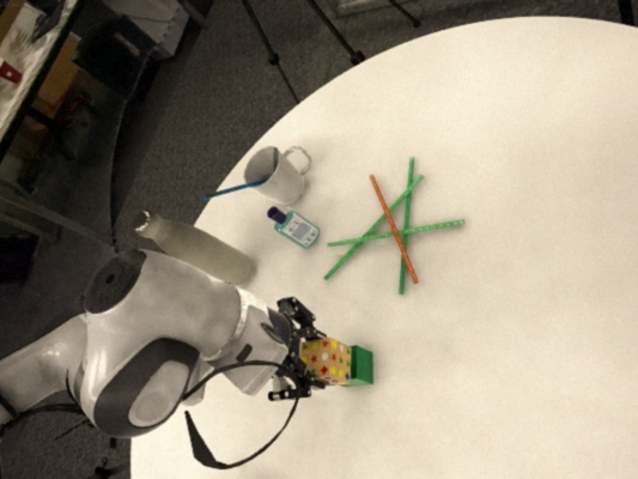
Can you tell how far the small teal bottle @ (x=295, y=223) is from the camera (centimeters)? Leave out the unit. Answer: 91.8
What's the camera's distance to pixel (x=393, y=271) (centimeters)? Leave out the unit. Answer: 83.9
Which one is less deep in the scene, the white mug @ (x=291, y=185) or pixel (x=459, y=181)? Answer: pixel (x=459, y=181)
Using depth, how far is the white mug @ (x=291, y=185) from the small teal bottle @ (x=295, y=223) (centimeters)? Leave out the unit. Answer: 11.5
Pixel (x=224, y=293) — depth (centimeters)? Leave out the unit. Answer: 55.2
Guess how far pixel (x=322, y=417) is from the lens. Report lengths in centimeters. Leave out the unit. Answer: 80.9
